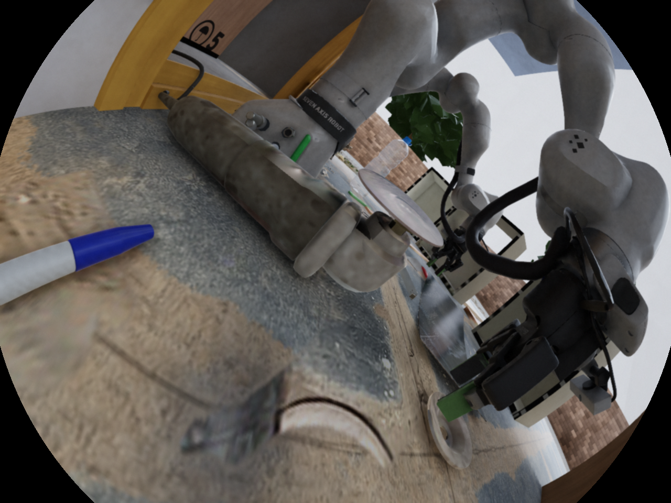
measured depth of the clear water bottle seen at (391, 159) (centimetres): 89.7
depth at pixel (410, 41) (centimetres): 23.6
camera depth of pixel (485, 131) (centimetres): 63.3
how much farther pixel (444, 72) is than the blue capped marker pen seen at (66, 263) (centimetres): 55.1
extra camera distance pixel (477, 130) compared to pixel (213, 163) (centimetres): 44.5
pixel (231, 171) camera depth (centimetres): 19.2
measured depth of pixel (528, 410) (centimetres): 44.3
measured distance the blue capped marker pen seen at (66, 263) to the clear water bottle seen at (391, 159) (centimetres): 98.2
